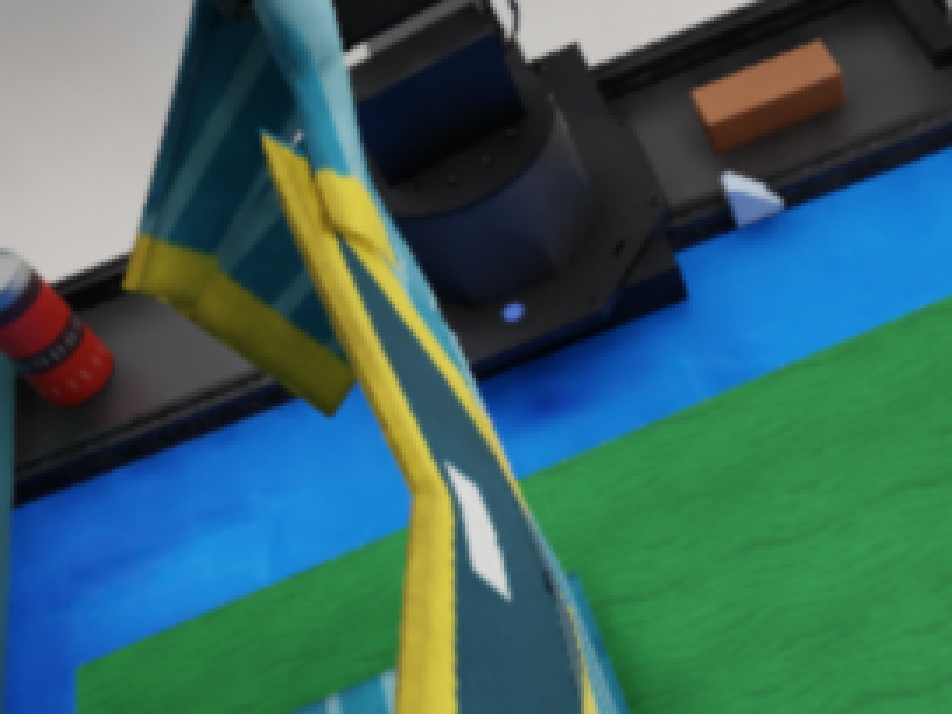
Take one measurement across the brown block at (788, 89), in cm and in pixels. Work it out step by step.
Actual size: about 9.3 cm
Opposite edges: (700, 125), (839, 69)
Apparent size = sqrt((839 - 700)^2 + (125 - 69)^2) = 150 px
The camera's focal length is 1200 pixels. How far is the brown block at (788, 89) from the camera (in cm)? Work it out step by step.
Depth = focal length * actual size / apparent size = 1200 * 9.3 / 150 = 74.4 cm
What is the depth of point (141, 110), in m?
1.026
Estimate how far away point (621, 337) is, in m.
0.710
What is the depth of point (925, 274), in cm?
67.0
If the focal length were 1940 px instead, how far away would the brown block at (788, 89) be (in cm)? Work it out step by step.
Depth = focal length * actual size / apparent size = 1940 * 9.3 / 150 = 120.3 cm
